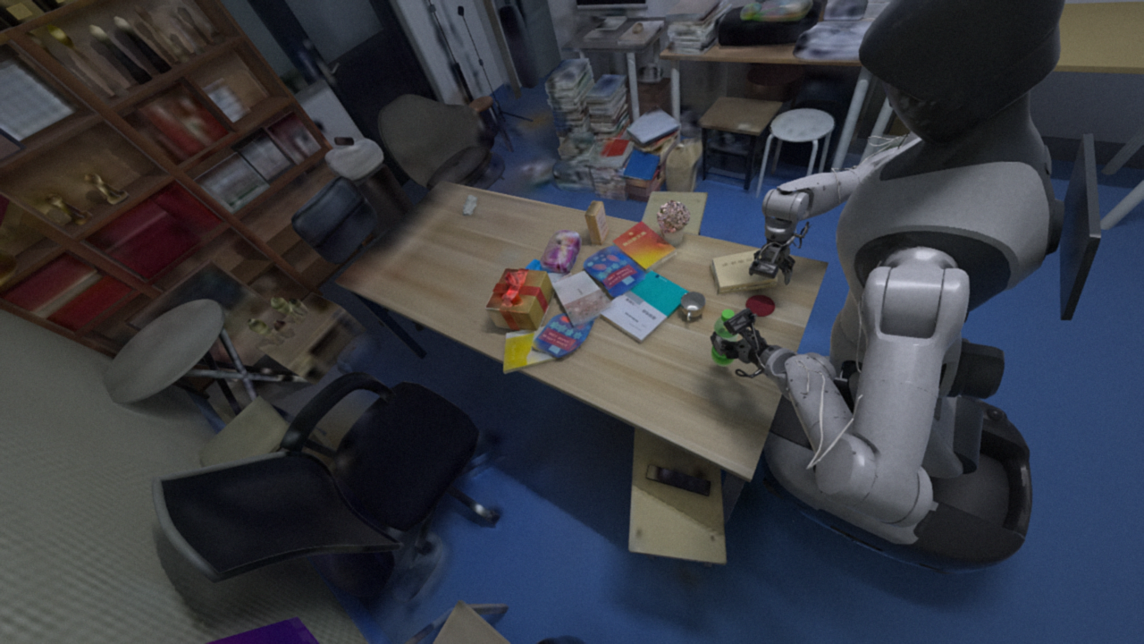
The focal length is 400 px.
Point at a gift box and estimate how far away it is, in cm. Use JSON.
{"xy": [516, 305], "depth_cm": 139.0}
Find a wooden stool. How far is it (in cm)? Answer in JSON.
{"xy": [656, 516], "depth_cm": 127.7}
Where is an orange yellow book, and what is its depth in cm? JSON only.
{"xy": [638, 239], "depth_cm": 158.4}
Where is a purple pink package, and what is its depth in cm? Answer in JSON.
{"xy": [557, 252], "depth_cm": 159.9}
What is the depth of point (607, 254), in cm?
157.1
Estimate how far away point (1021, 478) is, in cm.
123.9
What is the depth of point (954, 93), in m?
0.548
